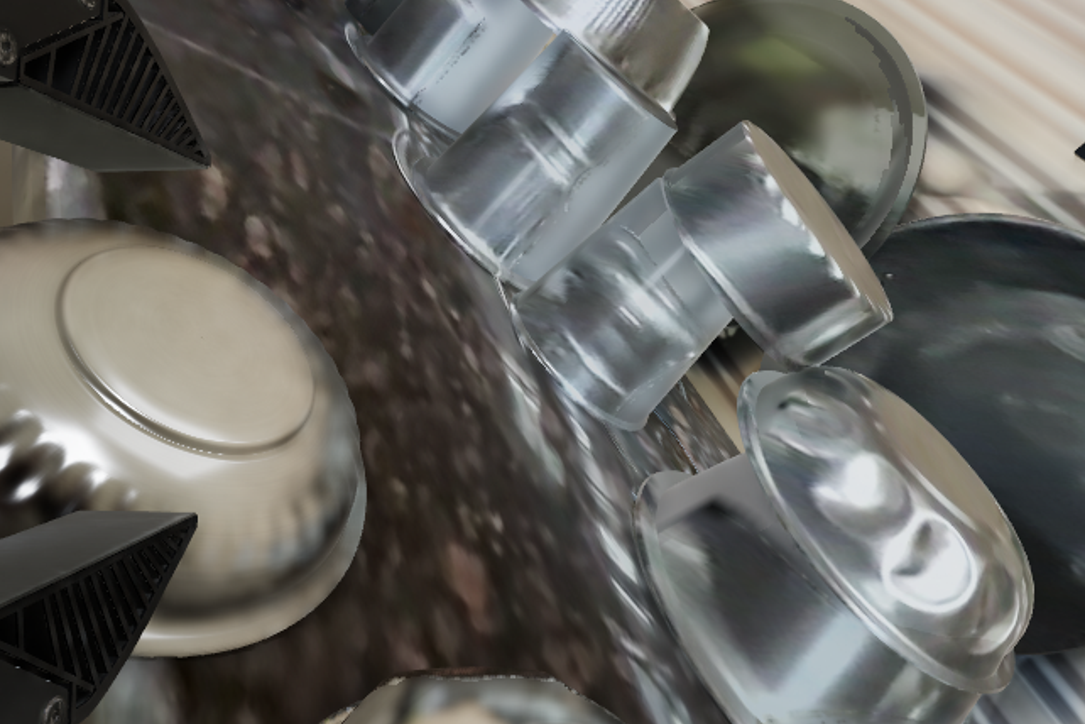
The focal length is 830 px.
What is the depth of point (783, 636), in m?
0.38
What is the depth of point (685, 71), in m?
0.64
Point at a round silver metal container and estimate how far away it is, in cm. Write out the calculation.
Location: (752, 246)
Edge pixels: (704, 147), (840, 351)
Size in the image = √((840 − 704)² + (351 − 147)²) = 245 px
True size ≈ 13.5 cm
Distance = focal length × true size ÷ size in the image = 830 × 13.5 ÷ 245 = 45.7 cm
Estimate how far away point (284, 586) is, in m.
0.25
